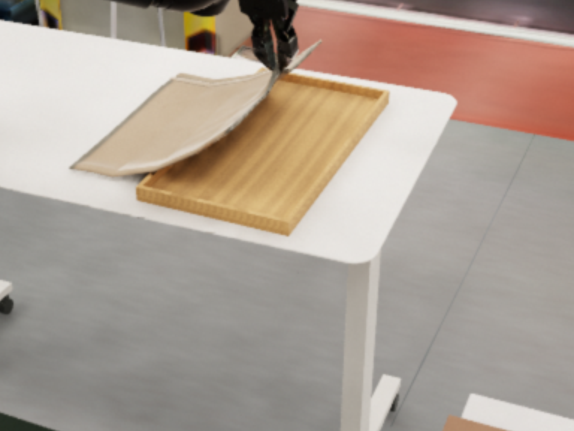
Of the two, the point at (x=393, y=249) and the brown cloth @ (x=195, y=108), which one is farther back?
the point at (x=393, y=249)
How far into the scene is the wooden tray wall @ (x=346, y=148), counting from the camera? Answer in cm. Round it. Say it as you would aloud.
one hundred seventy-eight centimetres
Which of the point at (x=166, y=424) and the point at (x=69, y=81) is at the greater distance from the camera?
the point at (x=166, y=424)
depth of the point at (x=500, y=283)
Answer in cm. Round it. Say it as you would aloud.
two hundred eighty-six centimetres
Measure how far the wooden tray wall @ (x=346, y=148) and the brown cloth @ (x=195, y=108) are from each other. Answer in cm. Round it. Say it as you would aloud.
thirty-one centimetres
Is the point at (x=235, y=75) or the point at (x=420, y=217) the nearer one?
the point at (x=235, y=75)
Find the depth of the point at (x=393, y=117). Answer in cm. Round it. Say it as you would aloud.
one hundred ninety-three centimetres
